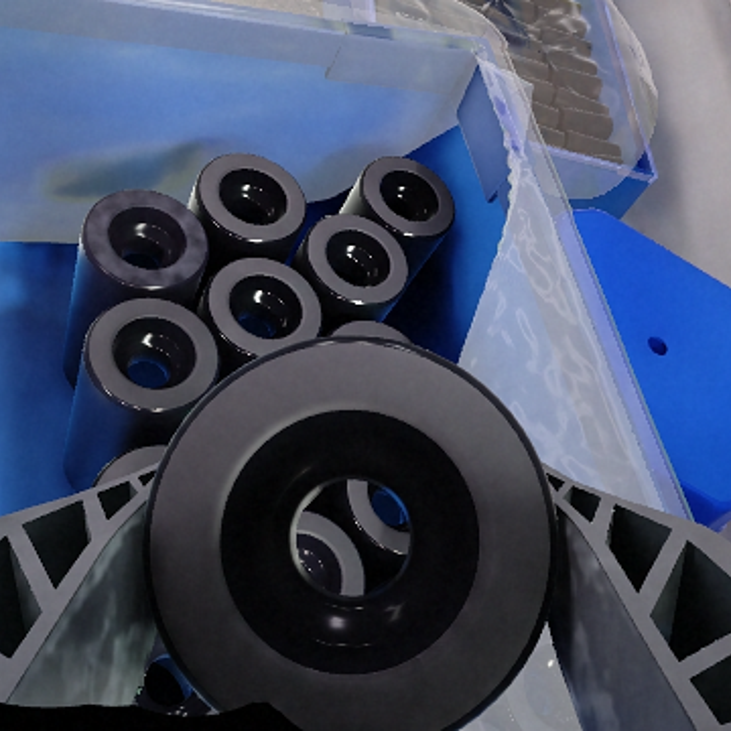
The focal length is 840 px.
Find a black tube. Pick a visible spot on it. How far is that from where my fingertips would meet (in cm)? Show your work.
Where the fingertips would meet: pixel (352, 496), depth ≈ 14.0 cm
Black tube: pixel (419, 226), depth ≈ 40.4 cm
Forward = object depth − fingertip depth = 40.4 − 14.0 = 26.4 cm
Right of the fingertips ≈ 2.9 cm
Down from the fingertips ≈ -8.9 cm
Distance = √(forward² + right² + down²) = √(26.4² + 2.9² + (-8.9)²) = 28.0 cm
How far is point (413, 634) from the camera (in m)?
0.107
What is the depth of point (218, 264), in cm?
38.0
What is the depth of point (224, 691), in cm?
9.8
